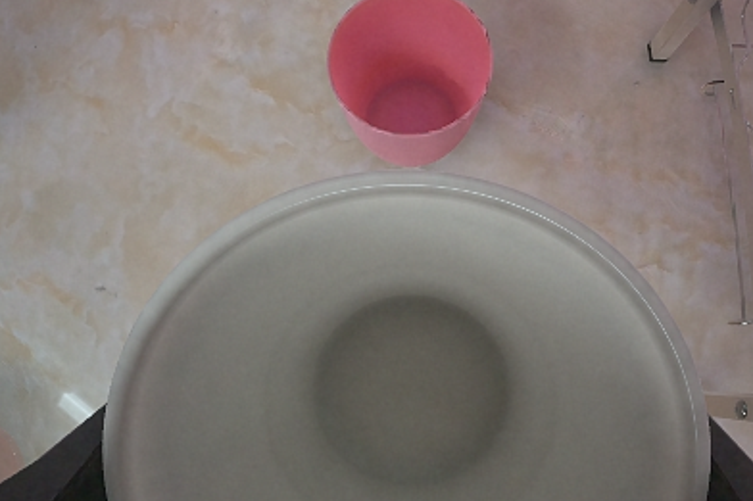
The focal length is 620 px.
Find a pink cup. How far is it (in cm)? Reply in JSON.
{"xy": [412, 41], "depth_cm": 34.9}
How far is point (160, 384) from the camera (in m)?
0.082
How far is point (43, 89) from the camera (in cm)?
39.1
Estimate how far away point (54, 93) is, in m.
0.390
